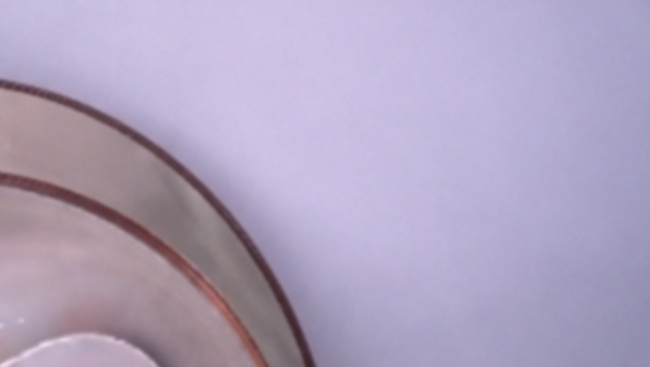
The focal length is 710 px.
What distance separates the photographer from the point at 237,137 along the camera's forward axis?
188mm

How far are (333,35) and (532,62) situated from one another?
5.2cm

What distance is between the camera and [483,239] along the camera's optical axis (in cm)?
19.1

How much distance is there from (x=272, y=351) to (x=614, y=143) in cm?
10.3

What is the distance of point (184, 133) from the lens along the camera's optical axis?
0.187 metres

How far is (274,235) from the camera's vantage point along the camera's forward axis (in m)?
0.186

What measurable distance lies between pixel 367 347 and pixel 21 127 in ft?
0.333

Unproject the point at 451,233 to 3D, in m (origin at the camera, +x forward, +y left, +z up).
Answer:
(0.190, -0.031, -0.012)

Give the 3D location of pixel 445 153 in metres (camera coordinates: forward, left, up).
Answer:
(0.192, -0.030, 0.008)

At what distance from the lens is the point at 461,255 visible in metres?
0.190

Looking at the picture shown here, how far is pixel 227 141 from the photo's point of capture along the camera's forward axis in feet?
0.615

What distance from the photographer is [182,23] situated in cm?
19.0

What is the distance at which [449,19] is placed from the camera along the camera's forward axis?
0.196m

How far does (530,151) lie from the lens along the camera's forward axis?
0.637 feet

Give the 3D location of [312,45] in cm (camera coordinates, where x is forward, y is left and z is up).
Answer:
(19.2, 0.4, 3.7)

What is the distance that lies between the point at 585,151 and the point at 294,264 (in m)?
0.079
